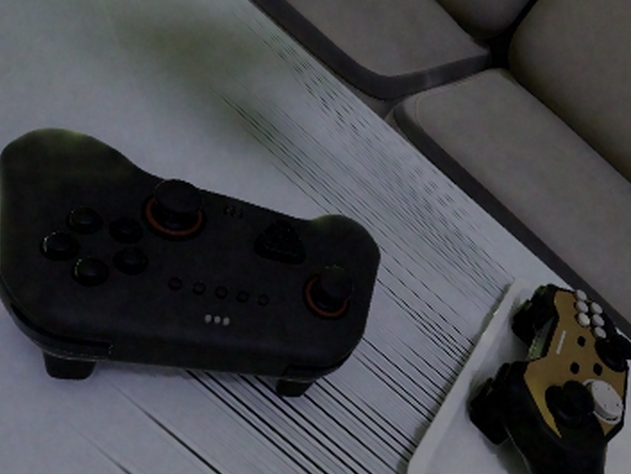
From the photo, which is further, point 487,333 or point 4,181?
point 487,333

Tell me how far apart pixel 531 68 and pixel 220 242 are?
3.084ft

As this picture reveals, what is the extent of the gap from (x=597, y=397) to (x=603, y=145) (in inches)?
34.19

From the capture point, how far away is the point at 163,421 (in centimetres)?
17.6

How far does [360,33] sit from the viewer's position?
0.70m

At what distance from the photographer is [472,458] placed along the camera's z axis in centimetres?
20.4

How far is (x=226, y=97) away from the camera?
0.33 meters

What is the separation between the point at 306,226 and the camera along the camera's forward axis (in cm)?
20.6

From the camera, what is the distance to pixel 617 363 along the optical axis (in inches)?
8.74

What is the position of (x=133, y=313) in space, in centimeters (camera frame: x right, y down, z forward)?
(-5.5, 2.6, 15.7)

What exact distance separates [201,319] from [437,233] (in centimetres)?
21.3

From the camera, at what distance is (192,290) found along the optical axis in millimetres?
168

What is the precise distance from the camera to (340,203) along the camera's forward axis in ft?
1.00

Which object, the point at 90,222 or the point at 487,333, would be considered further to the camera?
the point at 487,333

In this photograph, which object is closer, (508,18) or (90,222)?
(90,222)

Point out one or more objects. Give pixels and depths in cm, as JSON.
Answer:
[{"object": "copper black game controller", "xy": [547, 417], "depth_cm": 18.2}, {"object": "dark grey controller", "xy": [133, 237], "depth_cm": 17.0}]

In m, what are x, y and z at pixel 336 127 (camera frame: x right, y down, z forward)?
(0.022, -0.084, 0.365)

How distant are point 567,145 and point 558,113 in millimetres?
129
